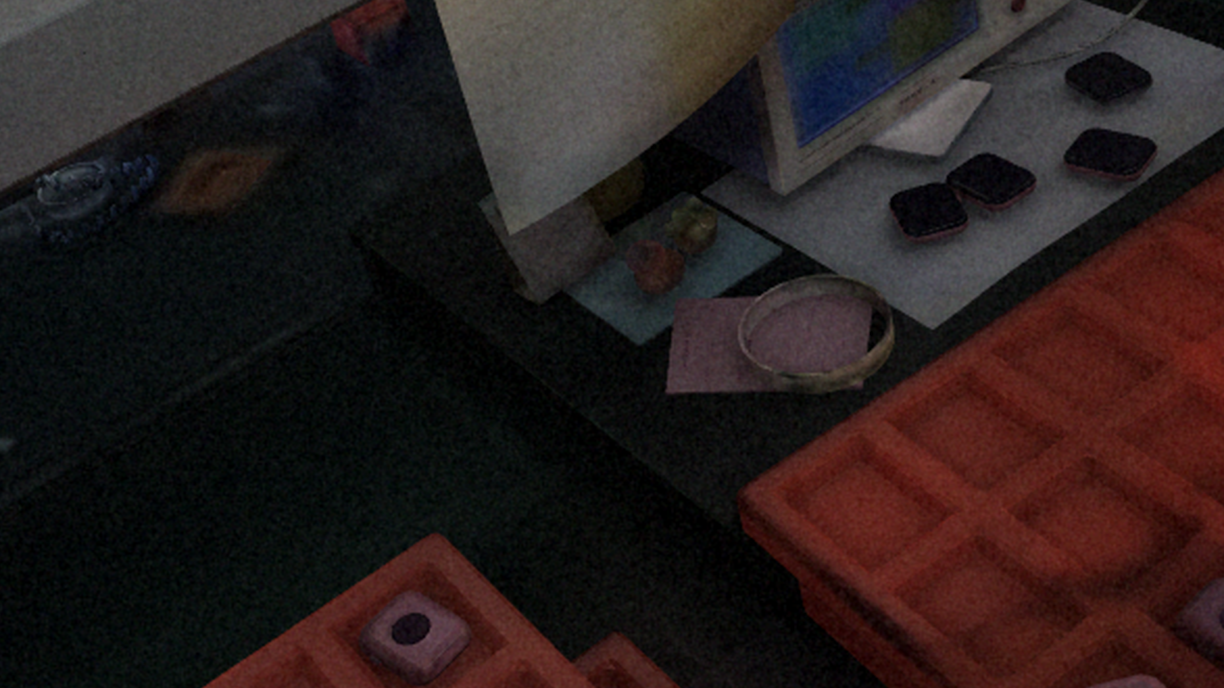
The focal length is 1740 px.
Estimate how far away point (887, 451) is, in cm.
85.0
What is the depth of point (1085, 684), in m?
0.739
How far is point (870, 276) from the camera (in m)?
0.999
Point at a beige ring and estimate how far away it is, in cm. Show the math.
Location: (812, 282)
Edge pixels: (738, 334), (894, 334)
Apparent size = 894 - 738 = 156 px
Physical size ≈ 8.5 cm
Depth = focal length × physical size / apparent size = 1740 × 8.5 / 156 = 94.8 cm
